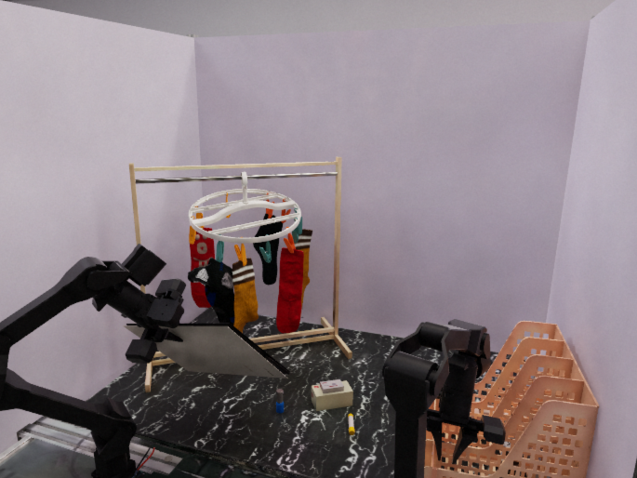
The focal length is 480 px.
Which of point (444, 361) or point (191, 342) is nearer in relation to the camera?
point (444, 361)

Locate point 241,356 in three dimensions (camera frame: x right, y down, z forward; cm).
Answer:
(-16.8, 25.6, 105.0)

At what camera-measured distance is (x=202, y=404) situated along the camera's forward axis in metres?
1.28

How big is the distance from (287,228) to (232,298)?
0.834 ft

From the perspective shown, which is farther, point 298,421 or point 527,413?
point 298,421

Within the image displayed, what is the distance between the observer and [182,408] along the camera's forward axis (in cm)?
126.2

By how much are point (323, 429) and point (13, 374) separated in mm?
684

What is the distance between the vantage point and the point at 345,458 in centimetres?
109.3

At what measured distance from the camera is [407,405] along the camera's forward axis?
71.7 cm

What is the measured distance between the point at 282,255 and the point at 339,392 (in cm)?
42.0

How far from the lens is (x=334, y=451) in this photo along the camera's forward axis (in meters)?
1.11

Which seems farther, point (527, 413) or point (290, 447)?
point (290, 447)

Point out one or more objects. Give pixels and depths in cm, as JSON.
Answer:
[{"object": "red sock", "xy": [284, 316], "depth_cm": 145.9}, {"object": "white round hanger", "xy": [297, 227], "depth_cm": 145.0}, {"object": "flat black-grey slab", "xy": [200, 340], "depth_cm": 103.7}, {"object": "wooden rack", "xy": [325, 325], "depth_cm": 170.2}, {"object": "mustard yellow sock", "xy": [250, 302], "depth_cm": 136.4}]

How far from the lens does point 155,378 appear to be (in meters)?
1.40

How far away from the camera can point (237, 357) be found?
1.06 metres

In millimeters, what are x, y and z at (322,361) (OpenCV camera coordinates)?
(11, 380, 1501)

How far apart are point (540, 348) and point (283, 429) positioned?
63.1 centimetres

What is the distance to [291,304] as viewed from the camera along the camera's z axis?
4.753 ft
